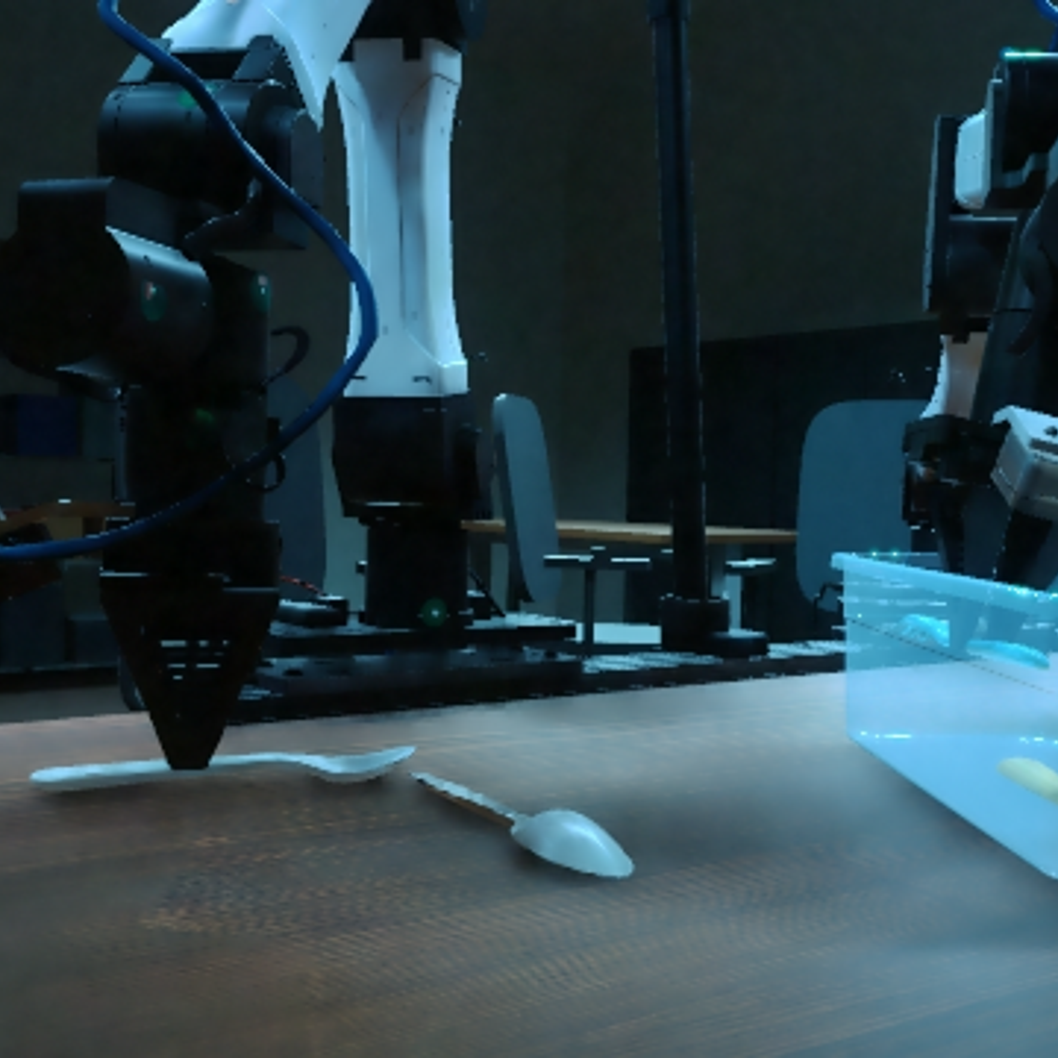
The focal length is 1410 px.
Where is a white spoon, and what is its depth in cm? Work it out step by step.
Position in the image: (104, 774)
Endpoints: (30, 779), (402, 763)
Apparent size = √((402 - 30)² + (779 - 763)²) = 372 px
Real size ≈ 15.1 cm
Distance = focal length × real size / apparent size = 1410 × 15.1 / 372 = 57.2 cm
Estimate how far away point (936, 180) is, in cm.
87.5
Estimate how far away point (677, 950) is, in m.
0.404
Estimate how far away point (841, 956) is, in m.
0.402
